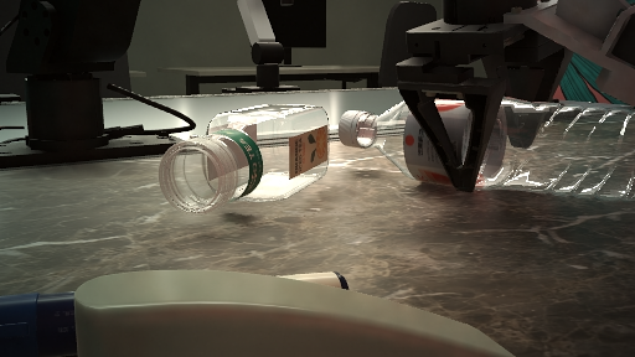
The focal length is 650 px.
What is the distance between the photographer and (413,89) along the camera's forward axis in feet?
1.27

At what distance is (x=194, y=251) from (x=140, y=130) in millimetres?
313

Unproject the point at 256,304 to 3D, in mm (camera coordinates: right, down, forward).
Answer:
(-12, 25, 129)

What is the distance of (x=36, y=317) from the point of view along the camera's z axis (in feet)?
0.63

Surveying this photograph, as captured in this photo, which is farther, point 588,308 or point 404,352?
point 588,308

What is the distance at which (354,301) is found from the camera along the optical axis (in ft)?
0.49

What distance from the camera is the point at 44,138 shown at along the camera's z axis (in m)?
0.54

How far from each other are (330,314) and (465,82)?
26.4 centimetres

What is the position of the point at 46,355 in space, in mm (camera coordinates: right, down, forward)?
(-82, 54, 196)

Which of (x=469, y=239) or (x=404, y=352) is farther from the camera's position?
(x=469, y=239)

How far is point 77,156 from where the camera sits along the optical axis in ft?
1.79

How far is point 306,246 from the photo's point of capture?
32.1 centimetres

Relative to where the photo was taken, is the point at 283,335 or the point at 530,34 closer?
the point at 283,335

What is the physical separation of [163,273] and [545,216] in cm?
29.3

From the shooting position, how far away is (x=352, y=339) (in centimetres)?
13.5

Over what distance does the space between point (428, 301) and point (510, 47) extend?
0.686 ft

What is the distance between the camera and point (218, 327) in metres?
0.12

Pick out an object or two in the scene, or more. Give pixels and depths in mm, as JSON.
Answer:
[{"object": "clear plastic container", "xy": [285, 160], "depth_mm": 395}]
